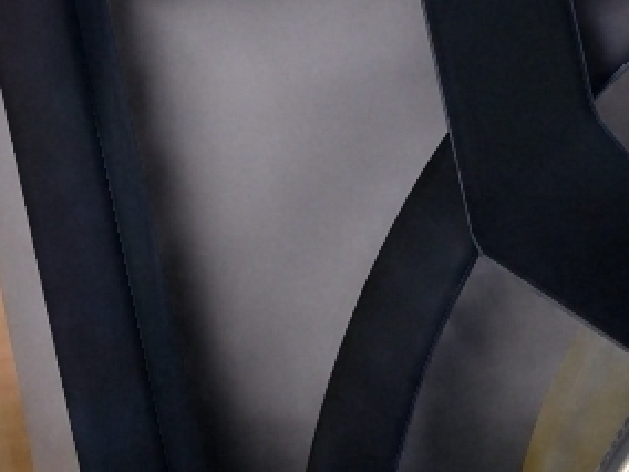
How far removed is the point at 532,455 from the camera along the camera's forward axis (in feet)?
0.431

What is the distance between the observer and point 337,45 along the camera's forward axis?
132 mm

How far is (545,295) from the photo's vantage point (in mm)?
114

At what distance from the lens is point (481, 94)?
4.42 inches

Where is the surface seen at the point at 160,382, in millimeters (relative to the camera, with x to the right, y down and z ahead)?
(-11, 10, 126)

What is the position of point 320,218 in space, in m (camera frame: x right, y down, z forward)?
(0.000, -0.001, 0.133)

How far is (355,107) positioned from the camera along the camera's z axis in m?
0.132

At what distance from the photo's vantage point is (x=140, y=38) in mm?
133

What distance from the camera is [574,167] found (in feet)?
0.368

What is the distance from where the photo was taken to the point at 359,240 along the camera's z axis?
0.133 m

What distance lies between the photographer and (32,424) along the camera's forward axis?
0.461ft
